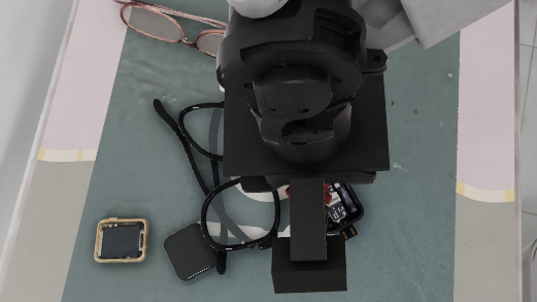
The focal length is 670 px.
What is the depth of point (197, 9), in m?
0.63
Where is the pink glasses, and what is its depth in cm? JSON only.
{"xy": [164, 25], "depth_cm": 60.1}
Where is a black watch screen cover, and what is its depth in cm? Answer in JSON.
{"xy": [194, 255], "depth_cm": 53.9}
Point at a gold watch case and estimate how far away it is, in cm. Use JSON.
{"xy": [119, 244], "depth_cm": 53.9}
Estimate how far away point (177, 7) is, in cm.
63.0
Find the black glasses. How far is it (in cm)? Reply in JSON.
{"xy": [232, 230], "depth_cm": 53.9}
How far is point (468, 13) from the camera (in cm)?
30.9
